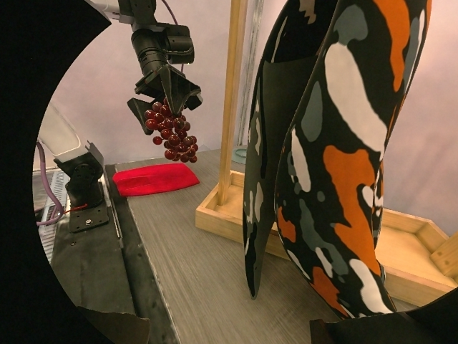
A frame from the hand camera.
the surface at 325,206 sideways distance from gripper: 3.0 inches right
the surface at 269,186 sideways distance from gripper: 2.2 inches right
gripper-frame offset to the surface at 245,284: 1.1 inches right; 4.7 inches down; 8.7 inches forward
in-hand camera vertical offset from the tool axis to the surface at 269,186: 2.3 inches up
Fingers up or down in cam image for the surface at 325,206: Up
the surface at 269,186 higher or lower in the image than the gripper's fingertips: Higher
